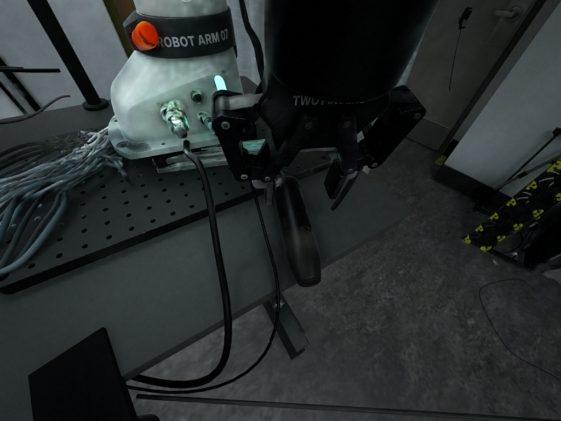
how much further is the point at <361, 314> than the point at <178, 300> from the cam
Measure in centimeters. Just the number. Answer: 90.5
Of the two, the point at <553, 168> and the black cylinder near <306, 264>, which is closest to the camera? Answer: black cylinder near <306, 264>
Quick one: the point at <69, 187> or the point at <120, 49>, which is farther out from the camera? Answer: point at <120, 49>
